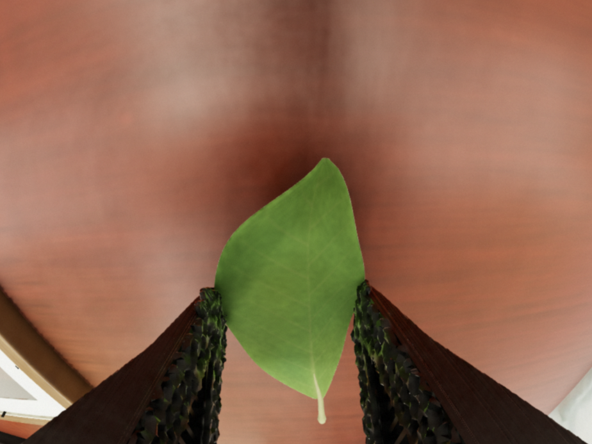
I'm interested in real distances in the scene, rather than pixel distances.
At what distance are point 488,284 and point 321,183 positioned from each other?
0.127 meters

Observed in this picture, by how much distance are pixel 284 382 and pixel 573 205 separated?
6.10 inches

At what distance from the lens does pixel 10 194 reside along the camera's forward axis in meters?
0.115

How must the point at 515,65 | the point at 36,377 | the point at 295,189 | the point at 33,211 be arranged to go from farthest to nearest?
the point at 36,377
the point at 33,211
the point at 515,65
the point at 295,189

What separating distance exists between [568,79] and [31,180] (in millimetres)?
218

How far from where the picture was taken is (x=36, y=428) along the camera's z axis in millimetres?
255

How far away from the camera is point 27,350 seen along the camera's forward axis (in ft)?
0.487

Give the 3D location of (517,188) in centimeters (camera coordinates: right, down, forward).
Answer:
(9.3, -1.6, 12.6)

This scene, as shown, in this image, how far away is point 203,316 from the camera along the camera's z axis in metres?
0.078

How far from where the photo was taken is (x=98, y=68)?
0.095m

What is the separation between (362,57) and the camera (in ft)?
0.327

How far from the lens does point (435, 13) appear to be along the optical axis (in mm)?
91

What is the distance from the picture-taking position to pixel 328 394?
201 millimetres

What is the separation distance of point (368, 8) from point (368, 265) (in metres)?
0.099

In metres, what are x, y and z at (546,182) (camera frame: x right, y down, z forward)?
(0.109, -0.020, 0.124)

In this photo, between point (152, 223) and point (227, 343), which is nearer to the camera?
point (152, 223)

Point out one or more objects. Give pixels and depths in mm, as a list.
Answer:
- green leaf (295, 282): 95 mm
